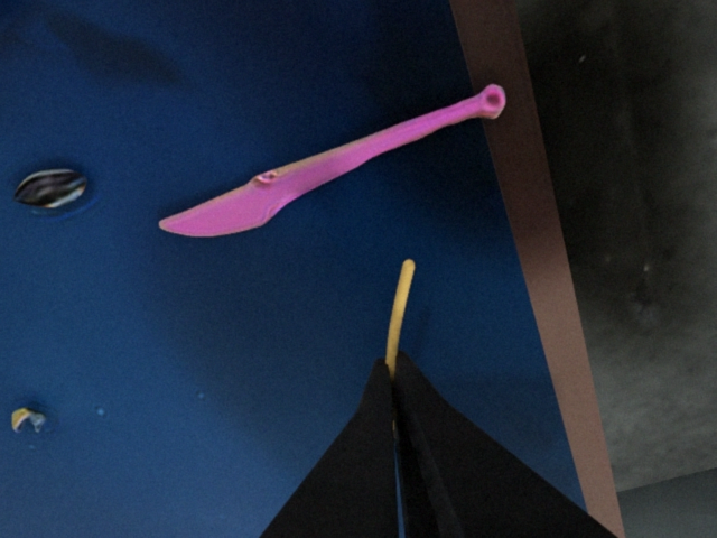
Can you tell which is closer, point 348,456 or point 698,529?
point 348,456

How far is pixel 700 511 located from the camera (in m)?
1.45

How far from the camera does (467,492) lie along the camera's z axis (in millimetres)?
60

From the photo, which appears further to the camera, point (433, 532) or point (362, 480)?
point (433, 532)

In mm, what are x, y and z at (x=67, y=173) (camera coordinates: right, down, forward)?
(-84, -28, 124)

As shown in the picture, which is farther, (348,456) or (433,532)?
(433,532)

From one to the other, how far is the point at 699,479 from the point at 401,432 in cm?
199.4

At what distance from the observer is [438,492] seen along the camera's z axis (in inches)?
2.60

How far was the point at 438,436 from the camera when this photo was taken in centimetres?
7.5

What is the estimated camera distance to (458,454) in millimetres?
70

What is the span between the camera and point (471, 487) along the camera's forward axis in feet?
0.20

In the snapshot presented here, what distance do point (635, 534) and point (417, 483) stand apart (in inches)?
73.68

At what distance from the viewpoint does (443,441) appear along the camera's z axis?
0.07m

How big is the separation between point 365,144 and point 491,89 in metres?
0.04

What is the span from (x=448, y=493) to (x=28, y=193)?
138 millimetres

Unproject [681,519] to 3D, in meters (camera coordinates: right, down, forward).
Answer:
(1.098, 0.851, 1.457)

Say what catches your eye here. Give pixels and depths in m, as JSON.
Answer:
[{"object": "loose sunflower seed", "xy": [64, 188], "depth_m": 0.125}, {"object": "thin yellow strand", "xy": [401, 297], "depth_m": 0.107}, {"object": "small curved fragment", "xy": [39, 416], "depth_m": 0.168}, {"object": "pink plastic knife", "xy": [245, 203], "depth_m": 0.130}]

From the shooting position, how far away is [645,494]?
155.8 centimetres
